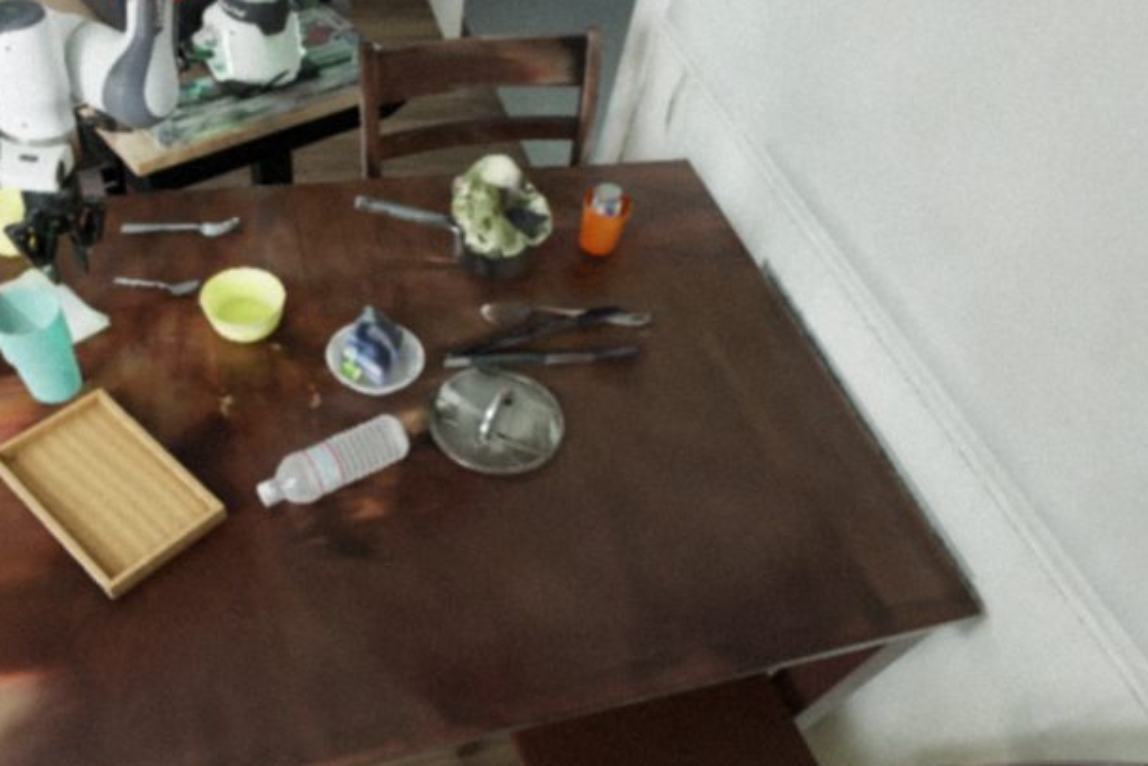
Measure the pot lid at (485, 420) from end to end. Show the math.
Actual size ≈ 19.2 cm
Opposite edges: (427, 420), (563, 420)
Size in pixels = 563 − 427 = 136 px
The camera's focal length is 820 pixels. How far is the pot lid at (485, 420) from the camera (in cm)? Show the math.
Depth = focal length × actual size ÷ size in pixels = 820 × 19.2 ÷ 136 = 115.8 cm
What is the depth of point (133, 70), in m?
0.959
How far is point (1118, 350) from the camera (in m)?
0.851
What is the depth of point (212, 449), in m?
1.076
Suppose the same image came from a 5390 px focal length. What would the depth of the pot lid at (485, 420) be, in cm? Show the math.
Depth = focal length × actual size ÷ size in pixels = 5390 × 19.2 ÷ 136 = 760.9 cm
